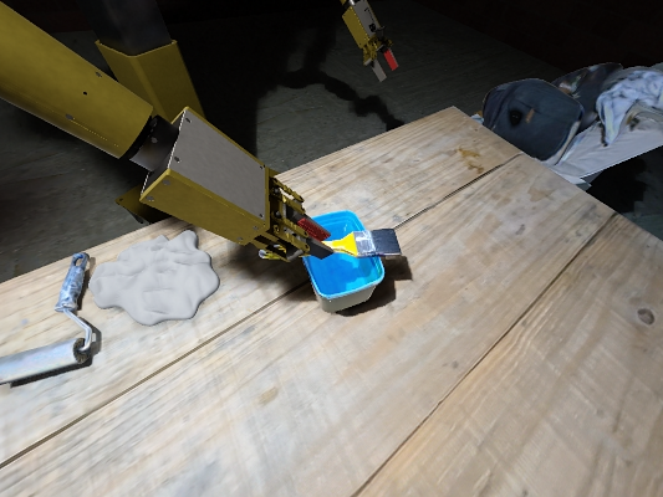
Tell me how far into the scene the surface at (35, 56) sits, measured from the camera. No need to be exact.

About 0.17 meters

Figure out whether the grey cloth rag located at (156, 282) or the backpack located at (549, 117) is nearer the camera.

The grey cloth rag

What depth would a depth sensor at the camera report for the surface at (321, 357)? No need to be exact.

About 0.40 meters

